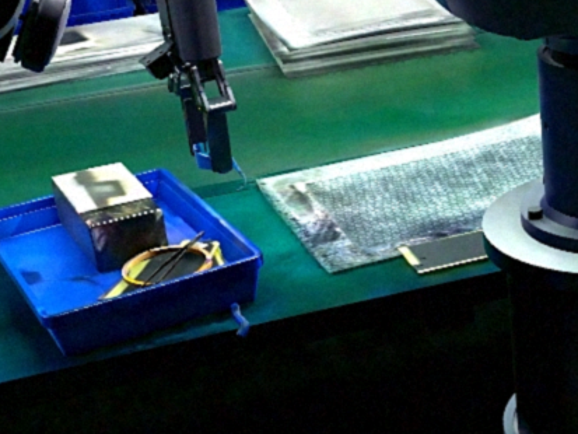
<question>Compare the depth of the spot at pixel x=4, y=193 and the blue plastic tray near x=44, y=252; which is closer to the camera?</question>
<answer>the blue plastic tray near x=44, y=252</answer>
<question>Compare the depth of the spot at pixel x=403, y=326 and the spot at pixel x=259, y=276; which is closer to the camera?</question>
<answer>the spot at pixel x=259, y=276</answer>
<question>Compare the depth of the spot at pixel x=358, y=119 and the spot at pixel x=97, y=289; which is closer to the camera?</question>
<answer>the spot at pixel x=97, y=289</answer>
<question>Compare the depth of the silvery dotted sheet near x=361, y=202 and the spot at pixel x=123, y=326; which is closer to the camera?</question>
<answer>the spot at pixel x=123, y=326</answer>
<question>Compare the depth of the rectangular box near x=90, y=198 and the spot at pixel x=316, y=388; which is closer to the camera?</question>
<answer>the rectangular box near x=90, y=198</answer>
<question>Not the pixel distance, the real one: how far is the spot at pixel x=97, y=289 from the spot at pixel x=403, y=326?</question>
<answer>5.2 feet</answer>
